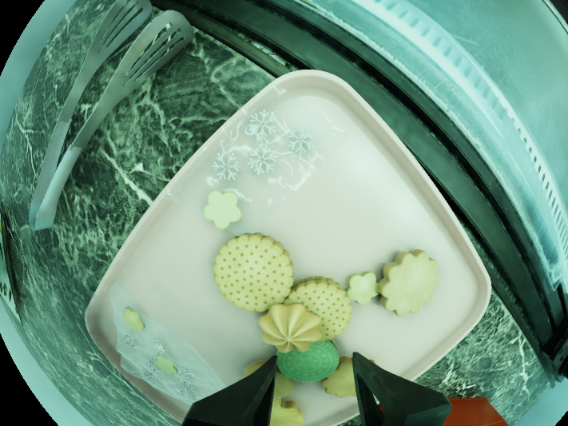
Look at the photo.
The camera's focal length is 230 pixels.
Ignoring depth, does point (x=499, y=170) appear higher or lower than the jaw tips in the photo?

Point (x=499, y=170) is higher in the photo.

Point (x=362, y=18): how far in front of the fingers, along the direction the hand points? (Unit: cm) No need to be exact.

About 1 centimetre.

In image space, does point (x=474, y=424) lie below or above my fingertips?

In the photo, point (x=474, y=424) is below the fingertips.

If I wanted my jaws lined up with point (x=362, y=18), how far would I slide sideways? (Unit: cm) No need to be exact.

Right by 3 centimetres.

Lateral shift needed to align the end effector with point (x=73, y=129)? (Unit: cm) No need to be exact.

Left by 22 centimetres.

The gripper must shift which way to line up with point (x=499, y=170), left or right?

Right.

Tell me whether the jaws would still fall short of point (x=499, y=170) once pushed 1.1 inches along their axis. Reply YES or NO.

NO.

